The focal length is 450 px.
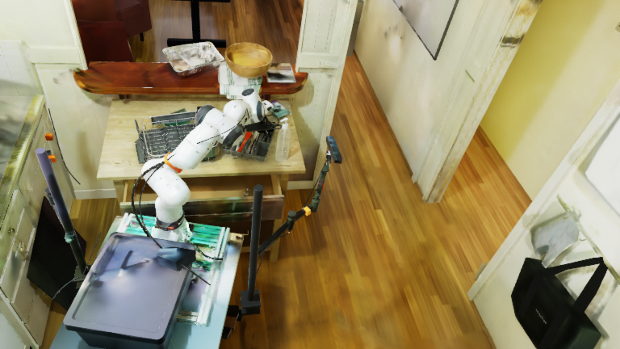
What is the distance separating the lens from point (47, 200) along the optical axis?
2676mm

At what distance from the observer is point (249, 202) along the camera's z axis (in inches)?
93.07

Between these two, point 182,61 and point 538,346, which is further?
point 182,61

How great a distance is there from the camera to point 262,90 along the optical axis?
268.3cm

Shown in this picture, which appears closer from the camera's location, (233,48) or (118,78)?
(118,78)

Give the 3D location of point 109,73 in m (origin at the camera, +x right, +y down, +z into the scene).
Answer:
(-1.146, -0.579, 2.592)

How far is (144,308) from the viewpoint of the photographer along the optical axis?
167.4cm

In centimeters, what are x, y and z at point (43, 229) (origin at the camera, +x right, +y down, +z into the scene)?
(-150.1, 30.8, 256.2)

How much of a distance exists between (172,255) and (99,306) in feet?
1.002

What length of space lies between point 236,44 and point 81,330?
1.785 metres

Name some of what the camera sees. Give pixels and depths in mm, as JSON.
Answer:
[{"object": "gray cutlery tray", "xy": [265, 147], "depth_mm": 2533}, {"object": "wooden bowl", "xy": [253, 65], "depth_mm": 2794}, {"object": "aluminum foil tray", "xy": [215, 58], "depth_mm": 2787}, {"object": "cabinet", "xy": [17, 303], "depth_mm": 2219}]

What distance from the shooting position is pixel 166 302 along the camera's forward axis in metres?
1.704

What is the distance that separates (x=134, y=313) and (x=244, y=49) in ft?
5.630

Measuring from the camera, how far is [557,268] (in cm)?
223.0

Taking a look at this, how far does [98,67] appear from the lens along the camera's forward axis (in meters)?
2.616

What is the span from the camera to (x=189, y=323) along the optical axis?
72.69 inches

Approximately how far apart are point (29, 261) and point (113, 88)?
1.017 metres

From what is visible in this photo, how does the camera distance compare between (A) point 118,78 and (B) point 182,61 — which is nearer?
(A) point 118,78
